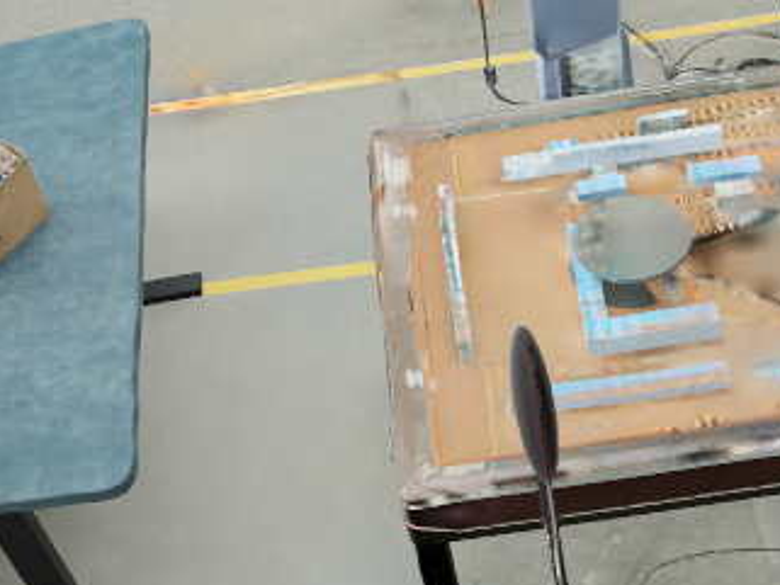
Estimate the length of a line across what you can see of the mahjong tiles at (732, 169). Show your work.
Physical size ≈ 14.2 cm
Opposite edges: (688, 175), (760, 166)
Size in the image = sqrt((760 - 688)^2 + (175 - 166)^2) = 73 px
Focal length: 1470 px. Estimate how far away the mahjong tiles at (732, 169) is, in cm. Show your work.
Distance = focal length * physical size / size in the image = 1470 * 14.2 / 73 = 285.9 cm
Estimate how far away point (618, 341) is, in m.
2.638
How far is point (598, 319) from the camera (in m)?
2.693
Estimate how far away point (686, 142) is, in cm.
293.9
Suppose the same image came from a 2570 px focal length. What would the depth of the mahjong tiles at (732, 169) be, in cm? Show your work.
Distance = focal length * physical size / size in the image = 2570 * 14.2 / 73 = 499.9 cm
